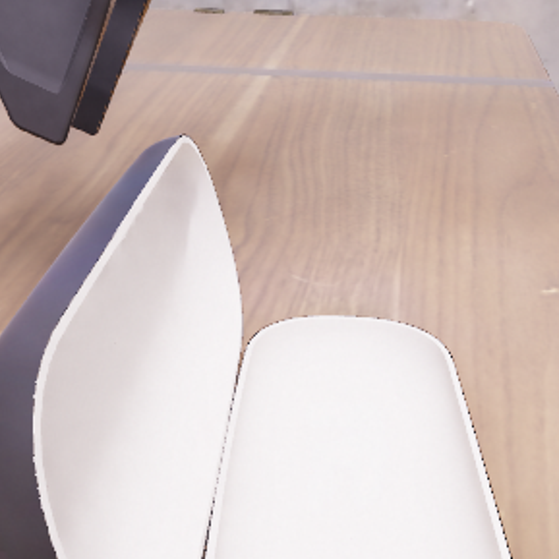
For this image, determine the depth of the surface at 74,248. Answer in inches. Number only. 5.8
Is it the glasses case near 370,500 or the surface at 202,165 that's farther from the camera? surface at 202,165
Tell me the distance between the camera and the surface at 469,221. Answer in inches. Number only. 14.4
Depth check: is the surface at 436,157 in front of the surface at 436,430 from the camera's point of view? No
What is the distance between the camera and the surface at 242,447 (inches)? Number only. 8.3
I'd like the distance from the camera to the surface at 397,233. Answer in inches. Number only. 14.0
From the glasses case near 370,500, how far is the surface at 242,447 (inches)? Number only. 1.5
